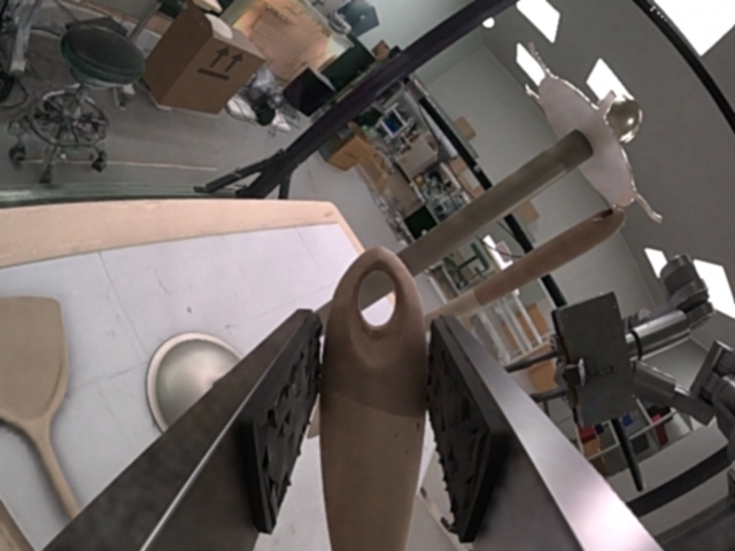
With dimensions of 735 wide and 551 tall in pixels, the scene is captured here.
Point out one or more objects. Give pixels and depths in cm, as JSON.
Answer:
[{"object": "steel utensil stand", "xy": [597, 149], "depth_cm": 15.7}]

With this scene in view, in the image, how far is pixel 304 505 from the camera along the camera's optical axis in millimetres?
335

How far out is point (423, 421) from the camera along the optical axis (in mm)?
81

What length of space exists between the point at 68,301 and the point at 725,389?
1044mm

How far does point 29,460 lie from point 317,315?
0.911 feet

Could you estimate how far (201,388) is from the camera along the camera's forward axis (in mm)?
306

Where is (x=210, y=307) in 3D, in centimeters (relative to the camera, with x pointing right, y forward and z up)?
(-19.0, 39.9, -3.8)

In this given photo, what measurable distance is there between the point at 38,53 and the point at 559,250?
1.996m

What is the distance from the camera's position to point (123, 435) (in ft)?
0.757

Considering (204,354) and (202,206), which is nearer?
(204,354)

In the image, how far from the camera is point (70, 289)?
0.832 ft

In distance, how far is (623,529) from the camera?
0.018m

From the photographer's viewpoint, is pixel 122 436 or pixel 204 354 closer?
pixel 122 436

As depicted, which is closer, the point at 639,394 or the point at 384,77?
the point at 639,394

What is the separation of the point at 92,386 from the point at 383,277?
0.870 feet

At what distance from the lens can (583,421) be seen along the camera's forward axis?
370mm

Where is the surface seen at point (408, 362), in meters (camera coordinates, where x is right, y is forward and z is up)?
(0.009, 0.078, -0.020)

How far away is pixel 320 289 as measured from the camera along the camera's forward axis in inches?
24.47
